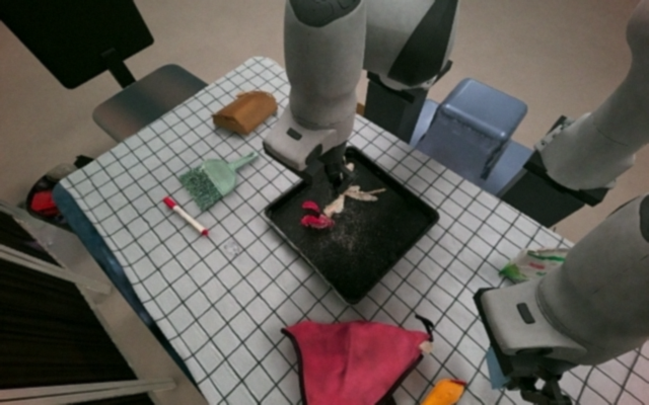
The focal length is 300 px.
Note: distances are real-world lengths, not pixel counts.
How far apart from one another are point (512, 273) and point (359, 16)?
21.70 inches

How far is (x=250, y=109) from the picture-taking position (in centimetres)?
77.7

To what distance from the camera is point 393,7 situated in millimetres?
319

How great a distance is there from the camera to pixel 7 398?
0.543 m

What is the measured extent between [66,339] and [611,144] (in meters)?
1.385

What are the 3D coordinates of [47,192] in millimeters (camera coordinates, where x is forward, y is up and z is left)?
(1190, 39, 1119)

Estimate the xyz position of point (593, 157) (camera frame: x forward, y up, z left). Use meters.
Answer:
(0.614, 0.094, -0.561)

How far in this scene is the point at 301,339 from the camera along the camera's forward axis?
1.787 ft

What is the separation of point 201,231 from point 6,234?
88.7 cm

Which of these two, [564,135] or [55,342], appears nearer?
[564,135]

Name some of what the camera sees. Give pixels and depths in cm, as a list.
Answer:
- orange rubber chicken (450, 389): 48.0 cm
- green hand brush (226, 174): 72.1 cm
- pink cloth (357, 365): 49.9 cm
- brown package (241, 116): 76.6 cm

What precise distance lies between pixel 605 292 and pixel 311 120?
31.9 centimetres

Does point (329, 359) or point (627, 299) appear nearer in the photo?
point (627, 299)

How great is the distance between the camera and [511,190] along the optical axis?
799 mm

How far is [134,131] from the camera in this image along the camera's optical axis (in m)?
1.126

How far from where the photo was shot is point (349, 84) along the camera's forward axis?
1.050 feet

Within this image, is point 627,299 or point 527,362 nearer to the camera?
point 627,299

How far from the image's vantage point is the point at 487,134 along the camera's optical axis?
2.565 feet
